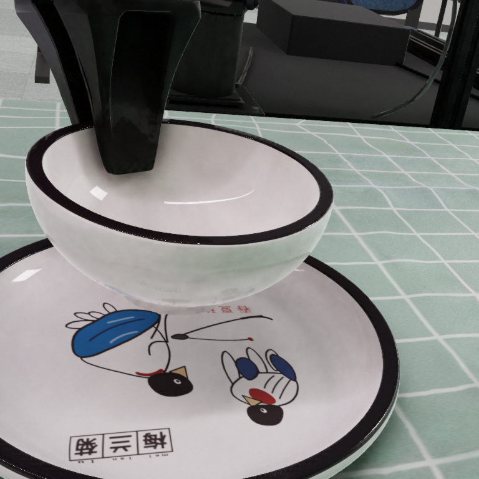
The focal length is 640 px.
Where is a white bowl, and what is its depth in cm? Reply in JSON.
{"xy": [198, 206], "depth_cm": 29.0}
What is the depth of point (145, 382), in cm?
25.8
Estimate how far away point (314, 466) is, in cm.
21.0
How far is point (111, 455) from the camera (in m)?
0.222
